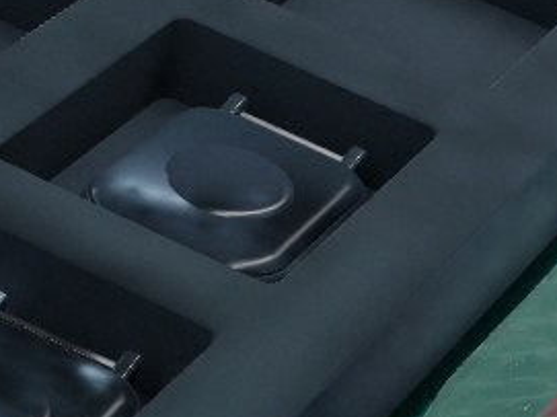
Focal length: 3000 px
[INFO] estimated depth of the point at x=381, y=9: 601 millimeters
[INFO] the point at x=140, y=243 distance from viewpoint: 480 millimeters
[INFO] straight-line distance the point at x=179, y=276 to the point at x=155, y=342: 11 millimeters
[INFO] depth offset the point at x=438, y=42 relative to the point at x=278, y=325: 126 millimeters
